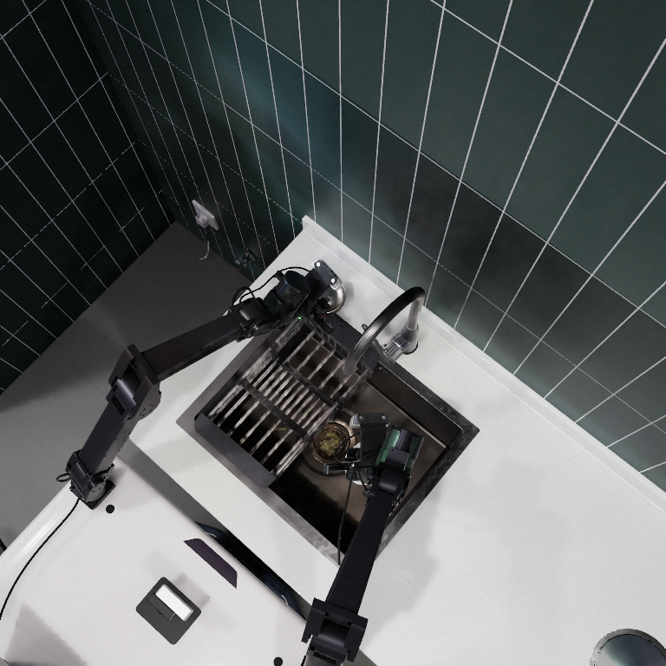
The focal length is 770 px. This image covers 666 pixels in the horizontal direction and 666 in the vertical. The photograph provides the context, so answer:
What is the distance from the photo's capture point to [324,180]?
4.894 feet

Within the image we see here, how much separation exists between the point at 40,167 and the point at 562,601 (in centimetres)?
157.5

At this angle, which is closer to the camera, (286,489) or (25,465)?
(286,489)

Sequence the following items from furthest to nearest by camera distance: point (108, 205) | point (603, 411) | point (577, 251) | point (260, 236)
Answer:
1. point (108, 205)
2. point (260, 236)
3. point (603, 411)
4. point (577, 251)

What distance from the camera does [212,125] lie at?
1690mm

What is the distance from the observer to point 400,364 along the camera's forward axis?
1666 mm

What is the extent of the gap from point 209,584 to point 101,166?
1196 millimetres

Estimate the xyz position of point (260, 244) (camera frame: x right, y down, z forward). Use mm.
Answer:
(-204, -248, 2176)

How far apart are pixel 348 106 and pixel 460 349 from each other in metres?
0.653

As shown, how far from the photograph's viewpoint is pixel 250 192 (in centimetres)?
186.9

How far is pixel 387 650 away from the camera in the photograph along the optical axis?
148.9 cm

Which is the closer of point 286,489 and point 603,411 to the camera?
point 603,411

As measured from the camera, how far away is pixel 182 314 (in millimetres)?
2589

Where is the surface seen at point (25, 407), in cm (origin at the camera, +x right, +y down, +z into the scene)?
(-99.4, 24.0, 249.7)

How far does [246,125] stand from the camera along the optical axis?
154.9 centimetres

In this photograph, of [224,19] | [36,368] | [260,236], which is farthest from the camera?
[36,368]

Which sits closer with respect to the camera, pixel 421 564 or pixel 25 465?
pixel 421 564

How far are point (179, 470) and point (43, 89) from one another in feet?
3.056

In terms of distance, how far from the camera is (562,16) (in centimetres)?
75.5

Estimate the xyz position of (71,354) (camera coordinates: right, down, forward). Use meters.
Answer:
(-0.864, 0.070, 2.550)

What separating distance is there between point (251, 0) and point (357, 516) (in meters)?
1.124

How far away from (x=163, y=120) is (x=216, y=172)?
17.8cm

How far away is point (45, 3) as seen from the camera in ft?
5.320
